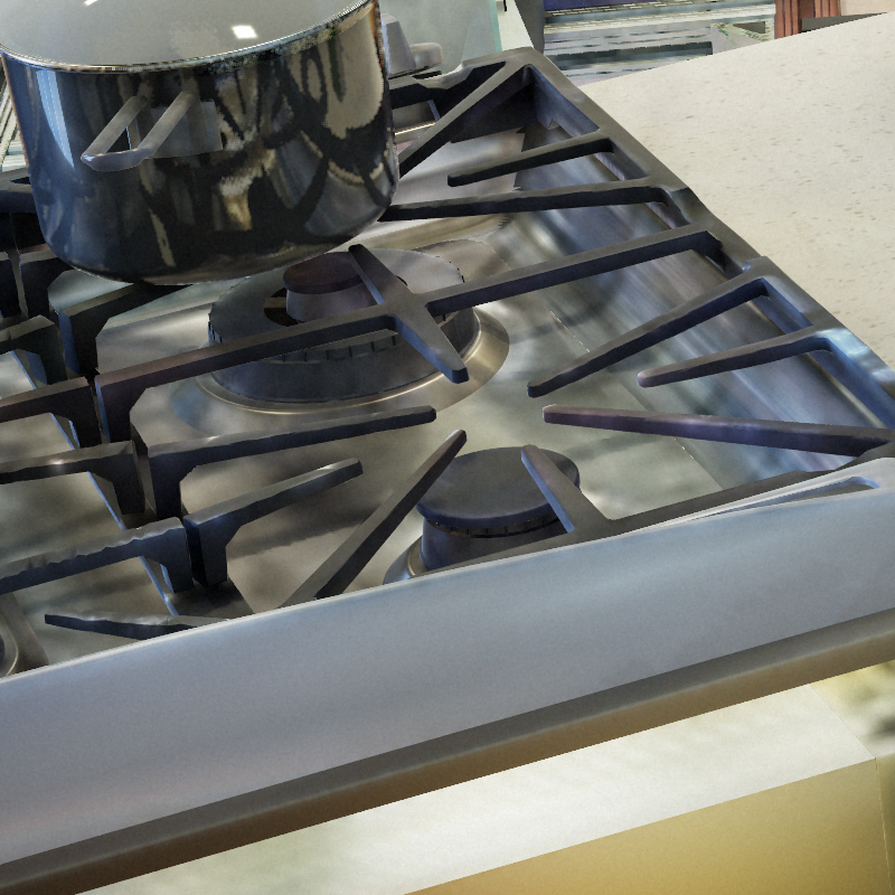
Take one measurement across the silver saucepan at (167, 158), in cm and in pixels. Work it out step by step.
True size ≈ 15.5 cm
Endpoints: (29, 178), (393, 127)
Size in pixels = sqrt((393 - 29)^2 + (178 - 127)^2) = 368 px
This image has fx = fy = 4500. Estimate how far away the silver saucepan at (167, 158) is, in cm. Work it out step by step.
Distance = focal length * true size / size in pixels = 4500 * 15.5 / 368 = 189.5 cm
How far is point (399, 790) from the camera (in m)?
1.56
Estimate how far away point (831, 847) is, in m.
1.64
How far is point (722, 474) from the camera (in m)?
1.84
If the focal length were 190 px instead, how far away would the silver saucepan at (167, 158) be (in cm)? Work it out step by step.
Distance = focal length * true size / size in pixels = 190 * 15.5 / 368 = 8.0 cm
